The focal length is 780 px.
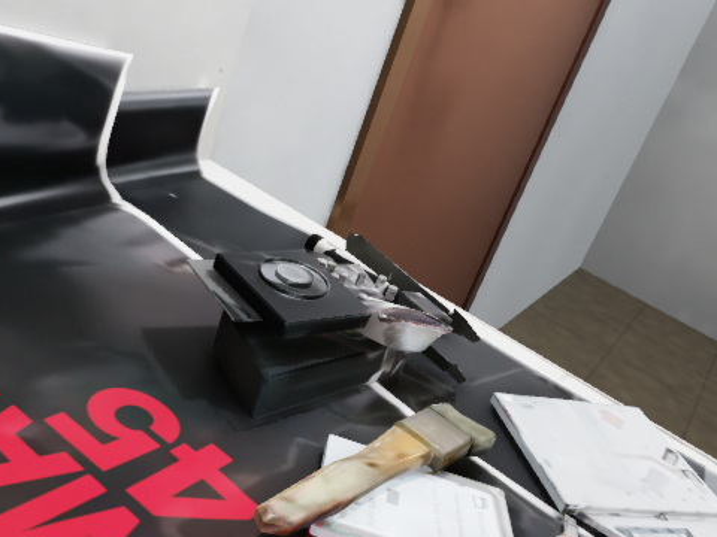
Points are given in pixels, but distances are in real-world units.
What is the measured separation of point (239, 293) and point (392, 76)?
58.6 cm

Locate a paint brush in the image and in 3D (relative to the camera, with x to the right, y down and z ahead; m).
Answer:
(433,430), at (0.041, 0.088, 0.422)

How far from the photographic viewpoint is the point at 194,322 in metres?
0.481

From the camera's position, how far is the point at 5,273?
453 mm

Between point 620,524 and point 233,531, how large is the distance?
0.730 ft

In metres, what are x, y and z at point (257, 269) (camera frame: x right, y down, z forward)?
(-0.058, 0.000, 0.453)

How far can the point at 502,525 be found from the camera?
392 millimetres

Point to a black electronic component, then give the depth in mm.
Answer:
[268, 282], 440 mm

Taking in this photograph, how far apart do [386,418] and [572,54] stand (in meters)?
1.301

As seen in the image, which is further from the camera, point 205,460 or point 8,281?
point 8,281

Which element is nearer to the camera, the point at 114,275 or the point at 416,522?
the point at 416,522

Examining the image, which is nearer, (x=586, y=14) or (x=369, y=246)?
(x=369, y=246)

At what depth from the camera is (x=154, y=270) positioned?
1.685 feet

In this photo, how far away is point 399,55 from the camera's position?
948 mm

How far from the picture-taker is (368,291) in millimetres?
501

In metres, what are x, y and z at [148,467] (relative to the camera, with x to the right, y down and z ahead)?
(-0.095, 0.091, 0.362)

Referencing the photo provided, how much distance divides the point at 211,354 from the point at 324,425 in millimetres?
81

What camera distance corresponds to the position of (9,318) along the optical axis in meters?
0.424

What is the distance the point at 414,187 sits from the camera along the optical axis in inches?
48.10
